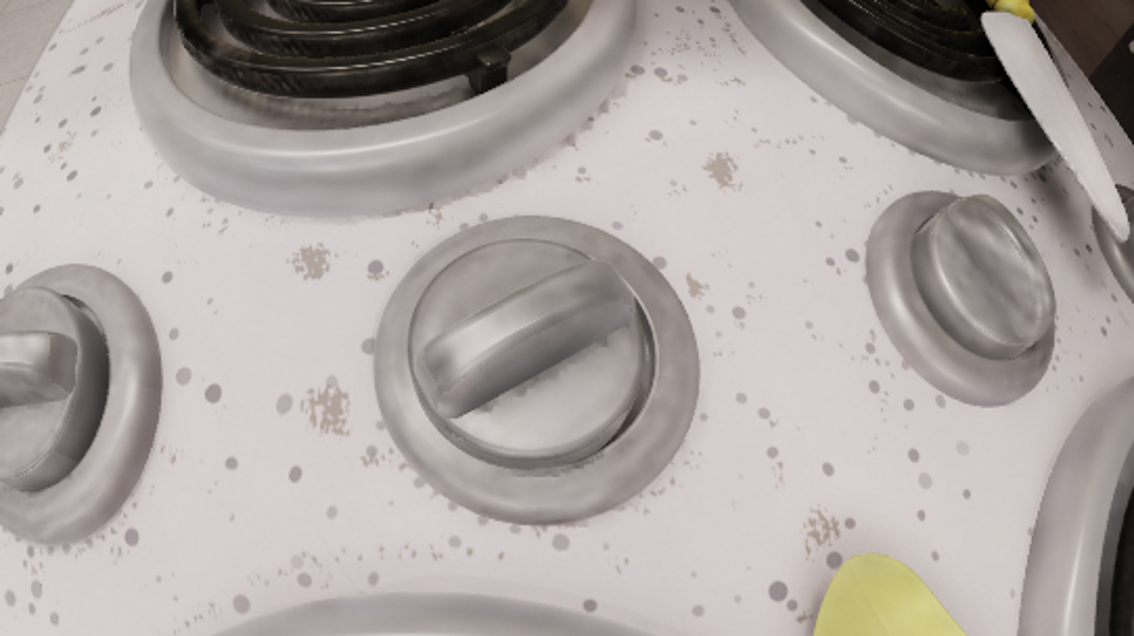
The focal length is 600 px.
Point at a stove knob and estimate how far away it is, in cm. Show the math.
Location: (572, 327)
Edge pixels: (412, 382), (642, 325)
Span in the image = √((642 - 412)² + (382 - 325)²) = 237 px
True span ≈ 3.5 cm
Distance from the camera = focal length × true span / span in the image = 600 × 3.5 / 237 = 8.9 cm
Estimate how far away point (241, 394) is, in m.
0.082
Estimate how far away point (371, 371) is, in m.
0.090
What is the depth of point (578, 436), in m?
0.081
